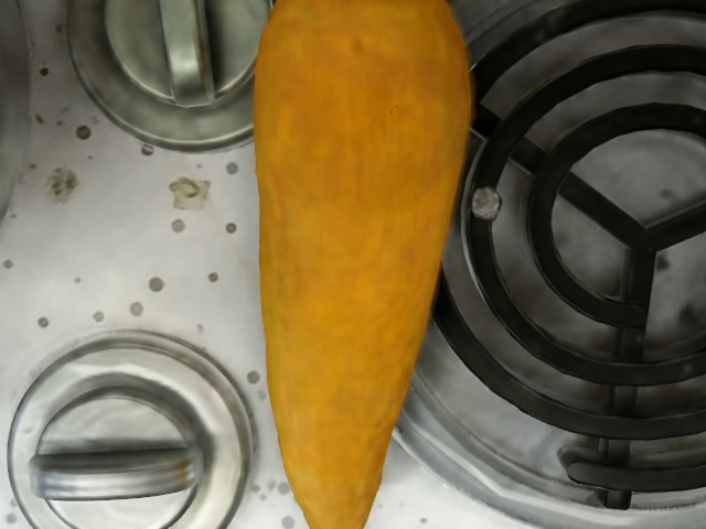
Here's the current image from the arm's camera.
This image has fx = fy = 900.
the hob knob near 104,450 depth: 192mm.
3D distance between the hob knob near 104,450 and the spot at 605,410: 106mm.
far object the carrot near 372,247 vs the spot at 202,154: The spot at 202,154.
